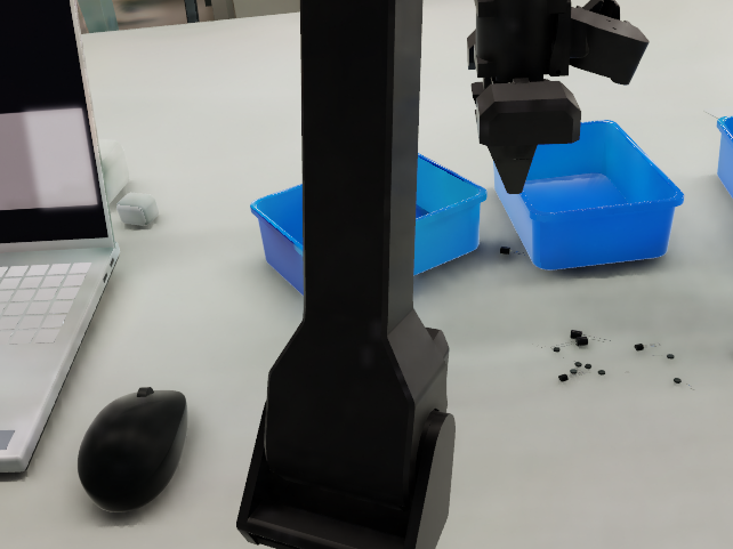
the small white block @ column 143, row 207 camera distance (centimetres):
78.6
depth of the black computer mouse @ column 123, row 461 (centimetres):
48.3
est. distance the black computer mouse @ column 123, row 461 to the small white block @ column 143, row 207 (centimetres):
35.8
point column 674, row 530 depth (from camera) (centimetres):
45.5
